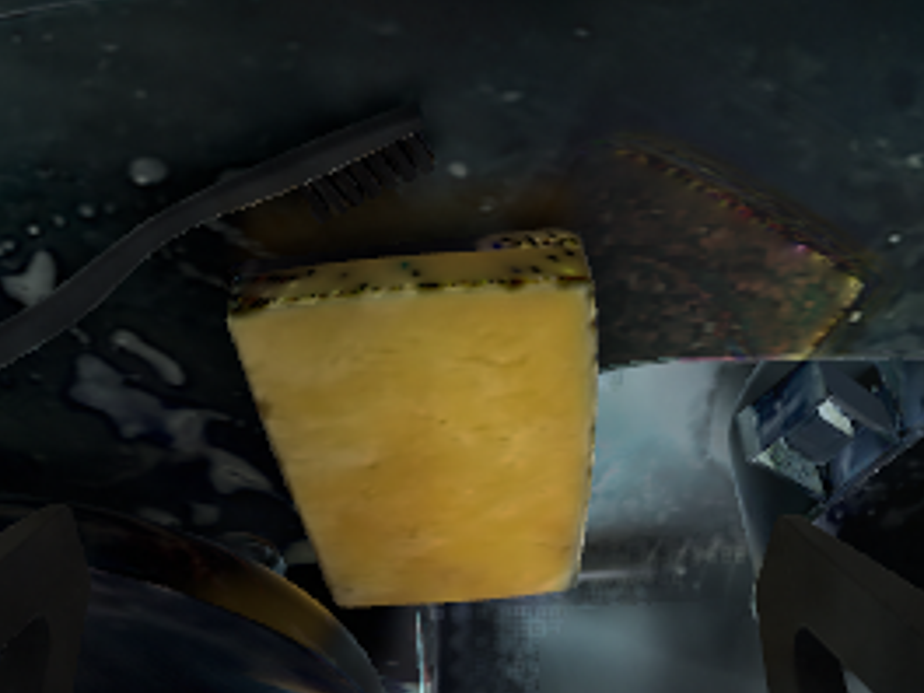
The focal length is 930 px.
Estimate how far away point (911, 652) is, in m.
0.075
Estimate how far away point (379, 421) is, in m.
0.209
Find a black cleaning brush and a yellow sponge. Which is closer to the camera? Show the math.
Black cleaning brush: pixel (393, 155), depth ≈ 17.4 cm
Yellow sponge: pixel (348, 365), depth ≈ 19.7 cm
Compare the depths: 17.4 < 19.7
Answer: black cleaning brush
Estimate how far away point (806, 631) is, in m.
0.101
